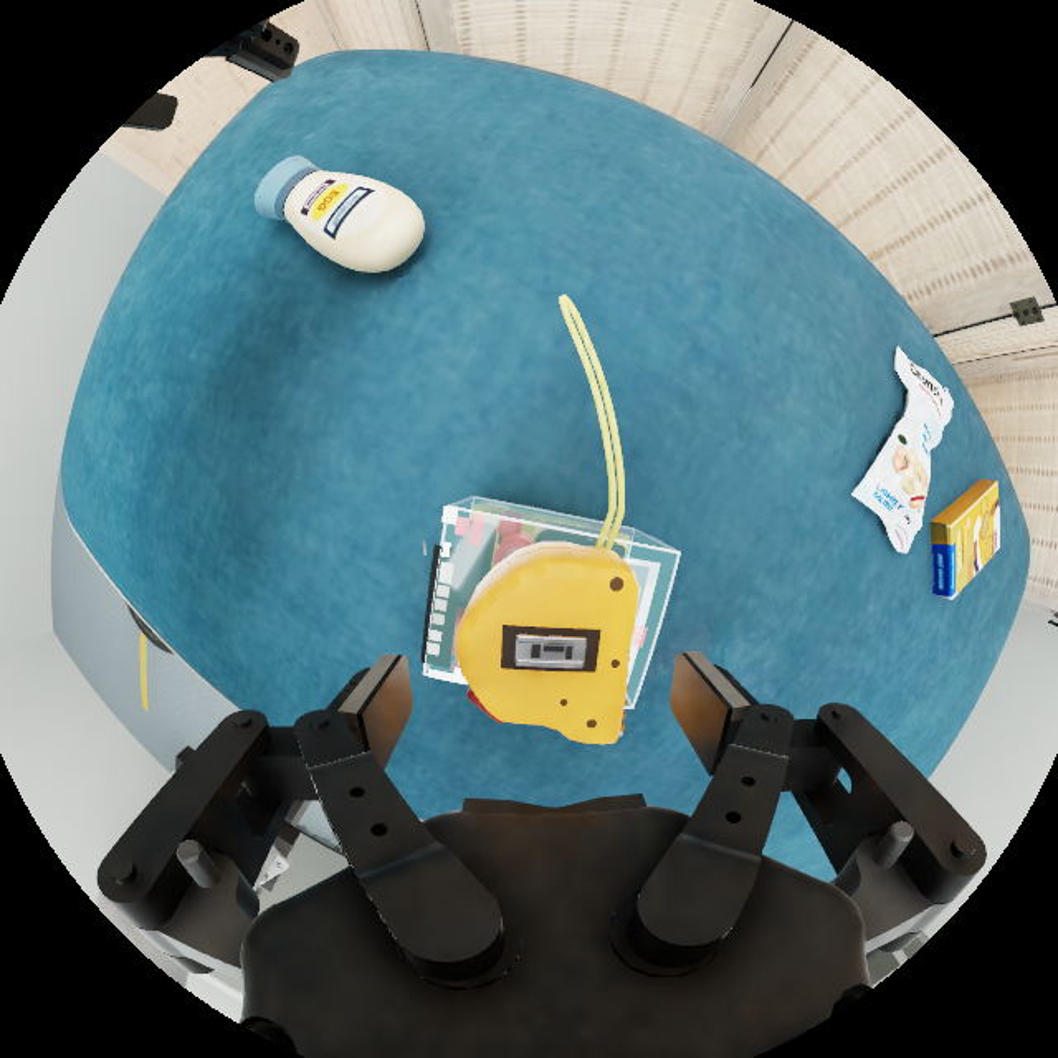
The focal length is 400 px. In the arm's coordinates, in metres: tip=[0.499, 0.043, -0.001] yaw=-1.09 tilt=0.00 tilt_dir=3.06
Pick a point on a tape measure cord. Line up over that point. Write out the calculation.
Tape measure cord: pixel (612, 536)
Going straight down, the gripper lands at: (541, 667)
Error right in the image ≈ 0.030 m
Error up in the image ≈ 0.040 m
Image right, in the arm's axes = (cos(yaw), sin(yaw)) = (cos(-1.09), sin(-1.09)) = (0.462, -0.887)
Image up, in the arm's axes = (-sin(yaw), cos(yaw)) = (0.887, 0.462)
Move = error right * image right + error up * image up = 0.030 * (0.462, -0.887) + 0.040 * (0.887, 0.462) = (0.049, -0.008) m
Goal = tip + move = (0.499, 0.043) + (0.049, -0.008) = (0.548, 0.035) m
Length of the move = sqrt(0.049^2 + (-0.008)^2) = 0.050 m
Lined up before moving (within 0.02 m)? 0.050 >= 0.02, so no
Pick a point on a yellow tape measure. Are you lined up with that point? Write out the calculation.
Yellow tape measure: pixel (551, 599)
Going straight down, the gripper lands at: (541, 667)
Error right in the image ≈ 0.004 m
Error up in the image ≈ 0.024 m
Image right, in the arm's axes = (cos(yaw), sin(yaw)) = (cos(-1.09), sin(-1.09)) = (0.462, -0.887)
Image up, in the arm's axes = (-sin(yaw), cos(yaw)) = (0.887, 0.462)
Move = error right * image right + error up * image up = 0.004 * (0.462, -0.887) + 0.024 * (0.887, 0.462) = (0.023, 0.008) m
Goal = tip + move = (0.499, 0.043) + (0.023, 0.008) = (0.522, 0.051) m
Length of the move = sqrt(0.023^2 + 0.008^2) = 0.024 m
Lined up (within 0.02 m)? 0.024 >= 0.02, so no
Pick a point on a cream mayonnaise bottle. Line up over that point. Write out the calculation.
Cream mayonnaise bottle: pixel (357, 204)
Going straight down, the gripper lands at: (541, 667)
Error right in the image ≈ -0.117 m
Error up in the image ≈ 0.253 m
Image right, in the arm's axes = (cos(yaw), sin(yaw)) = (cos(-1.09), sin(-1.09)) = (0.462, -0.887)
Image up, in the arm's axes = (-sin(yaw), cos(yaw)) = (0.887, 0.462)
Move = error right * image right + error up * image up = -0.117 * (0.462, -0.887) + 0.253 * (0.887, 0.462) = (0.170, 0.221) m
Goal = tip + move = (0.499, 0.043) + (0.170, 0.221) = (0.669, 0.264) m
Length of the move = sqrt(0.170^2 + 0.221^2) = 0.279 m
Lined up before moving (within 0.02 m)? 0.279 >= 0.02, so no
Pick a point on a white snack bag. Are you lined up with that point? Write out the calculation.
White snack bag: pixel (885, 488)
Going straight down, the gripper lands at: (541, 667)
Error right in the image ≈ 0.298 m
Error up in the image ≈ 0.067 m
Image right, in the arm's axes = (cos(yaw), sin(yaw)) = (cos(-1.09), sin(-1.09)) = (0.462, -0.887)
Image up, in the arm's axes = (-sin(yaw), cos(yaw)) = (0.887, 0.462)
Move = error right * image right + error up * image up = 0.298 * (0.462, -0.887) + 0.067 * (0.887, 0.462) = (0.197, -0.233) m
Goal = tip + move = (0.499, 0.043) + (0.197, -0.233) = (0.696, -0.190) m
Length of the move = sqrt(0.197^2 + (-0.233)^2) = 0.305 m
Lined up (within 0.02 m)? 0.305 >= 0.02, so no
